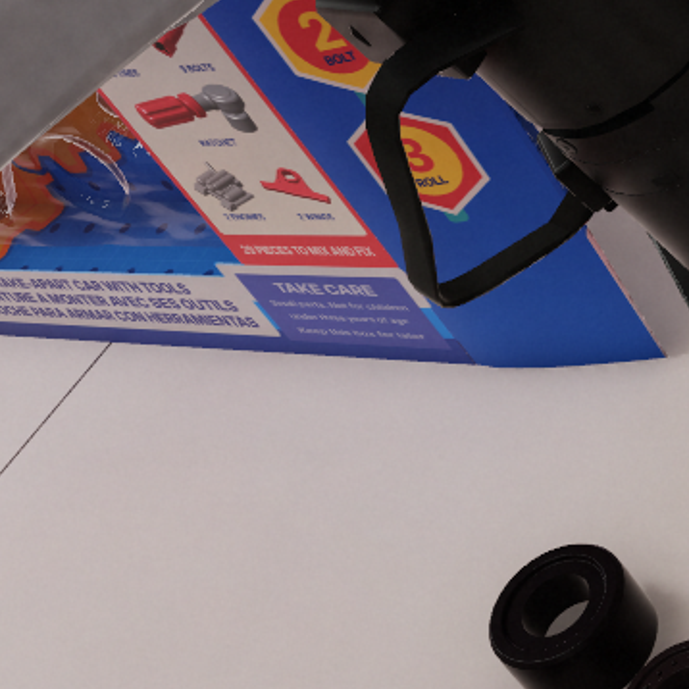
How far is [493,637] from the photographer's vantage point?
0.66 metres

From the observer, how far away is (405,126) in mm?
707

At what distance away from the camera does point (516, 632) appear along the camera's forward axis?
0.66 meters

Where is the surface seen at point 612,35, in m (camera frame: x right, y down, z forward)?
(0.049, -0.056, 0.419)

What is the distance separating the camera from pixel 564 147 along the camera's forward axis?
1.472 feet

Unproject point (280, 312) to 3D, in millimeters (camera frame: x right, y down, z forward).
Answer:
(-24, -12, 847)

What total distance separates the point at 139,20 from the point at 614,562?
334 mm

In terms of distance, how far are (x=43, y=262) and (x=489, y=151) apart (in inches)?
14.82

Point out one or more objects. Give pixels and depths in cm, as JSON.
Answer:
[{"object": "black tire", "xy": [584, 651], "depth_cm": 63.9}]

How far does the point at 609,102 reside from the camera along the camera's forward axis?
0.43 metres

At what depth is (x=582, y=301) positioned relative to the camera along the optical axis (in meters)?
0.74

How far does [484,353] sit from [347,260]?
0.185 feet

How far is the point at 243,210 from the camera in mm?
798

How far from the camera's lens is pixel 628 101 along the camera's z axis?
42.9cm

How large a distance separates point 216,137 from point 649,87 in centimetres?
35.4
